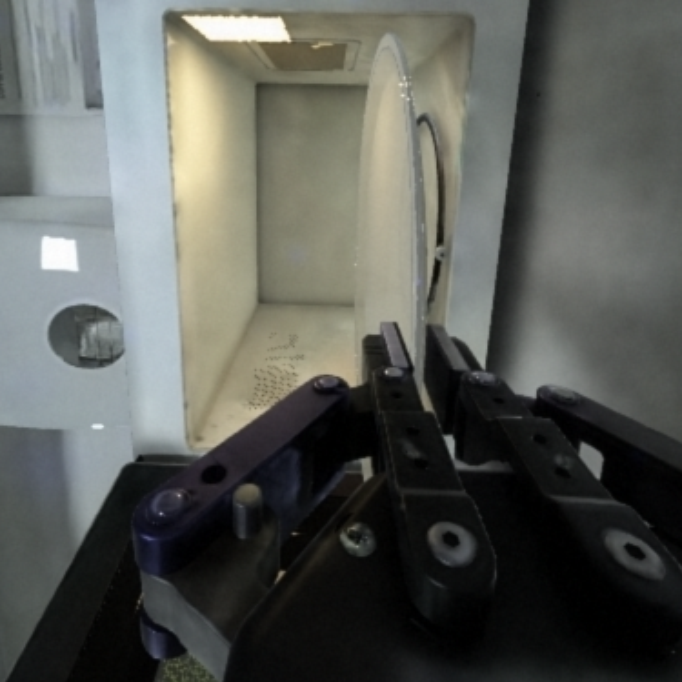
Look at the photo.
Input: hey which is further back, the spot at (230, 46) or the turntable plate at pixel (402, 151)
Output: The spot at (230, 46)
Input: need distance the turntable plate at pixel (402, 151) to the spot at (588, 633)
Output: ~16.8 centimetres
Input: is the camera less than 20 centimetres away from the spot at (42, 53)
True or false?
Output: False
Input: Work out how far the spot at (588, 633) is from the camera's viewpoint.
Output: ~7.0 centimetres
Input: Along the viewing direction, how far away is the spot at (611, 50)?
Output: ~15.0 centimetres
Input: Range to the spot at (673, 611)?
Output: ~6.5 centimetres
